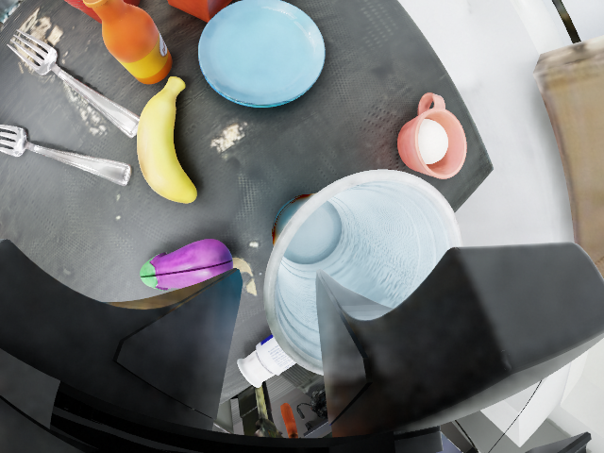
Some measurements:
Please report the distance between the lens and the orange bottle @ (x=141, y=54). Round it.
12 centimeters.
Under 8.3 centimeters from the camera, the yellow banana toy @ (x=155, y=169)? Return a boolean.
False
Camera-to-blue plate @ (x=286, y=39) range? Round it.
19 centimeters.
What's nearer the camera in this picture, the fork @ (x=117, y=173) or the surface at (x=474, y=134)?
The fork @ (x=117, y=173).
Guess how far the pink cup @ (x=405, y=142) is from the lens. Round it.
21 centimeters.
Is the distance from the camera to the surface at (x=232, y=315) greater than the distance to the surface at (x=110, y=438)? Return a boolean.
True
